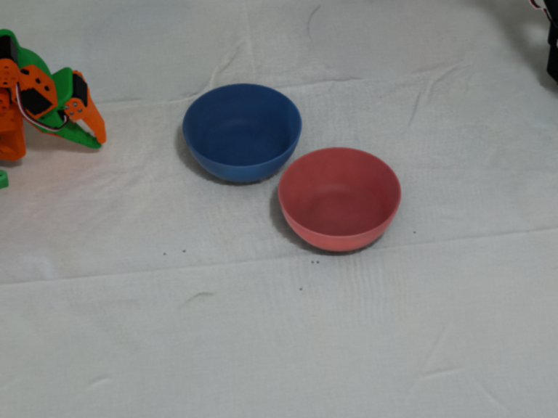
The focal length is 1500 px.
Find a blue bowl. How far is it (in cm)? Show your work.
Position in the image: (270, 125)
Endpoints: (183, 132), (300, 132)
Size in pixels = 300 − 183 = 117 px
Real size ≈ 12.6 cm
Depth = focal length × real size ÷ size in pixels = 1500 × 12.6 ÷ 117 = 161.5 cm
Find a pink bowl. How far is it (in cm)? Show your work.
Position in the image: (362, 191)
Endpoints: (278, 199), (400, 199)
Size in pixels = 400 − 278 = 122 px
Real size ≈ 12.5 cm
Depth = focal length × real size ÷ size in pixels = 1500 × 12.5 ÷ 122 = 153.7 cm
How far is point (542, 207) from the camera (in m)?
1.58
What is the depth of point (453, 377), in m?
1.44
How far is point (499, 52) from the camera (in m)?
1.75
